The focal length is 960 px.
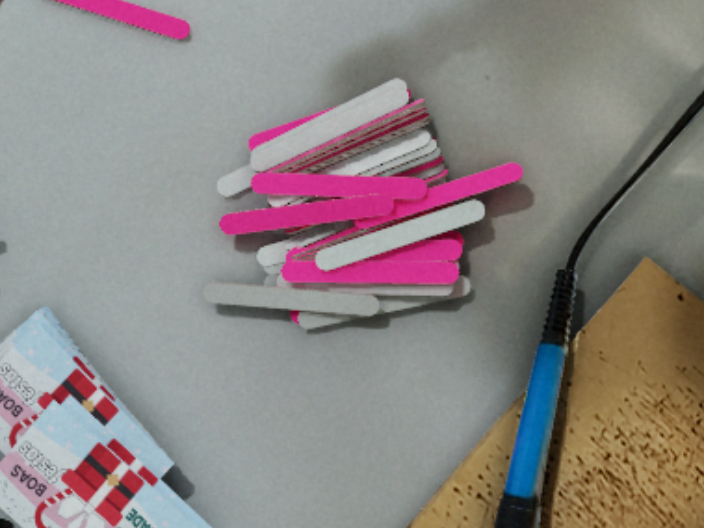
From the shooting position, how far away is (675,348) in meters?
0.432

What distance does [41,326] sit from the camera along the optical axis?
0.441 m

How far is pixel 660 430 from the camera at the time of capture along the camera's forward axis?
42.8cm

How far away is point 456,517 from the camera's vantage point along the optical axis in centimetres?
42.9

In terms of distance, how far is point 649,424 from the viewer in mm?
429

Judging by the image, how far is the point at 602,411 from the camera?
0.431 meters

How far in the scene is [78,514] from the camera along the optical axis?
1.388 feet

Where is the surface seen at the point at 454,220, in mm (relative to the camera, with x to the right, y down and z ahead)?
(47, -20, 436)

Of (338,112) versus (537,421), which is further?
(338,112)

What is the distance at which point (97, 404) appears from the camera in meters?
0.432

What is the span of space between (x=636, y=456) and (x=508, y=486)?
6.1cm

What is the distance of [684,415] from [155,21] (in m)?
0.309

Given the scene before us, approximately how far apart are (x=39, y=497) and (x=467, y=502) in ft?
0.618

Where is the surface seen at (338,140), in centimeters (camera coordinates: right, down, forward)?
(-0.6, -5.7, 44.3)

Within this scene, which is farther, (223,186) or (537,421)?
(223,186)

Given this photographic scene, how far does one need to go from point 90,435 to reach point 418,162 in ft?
0.628
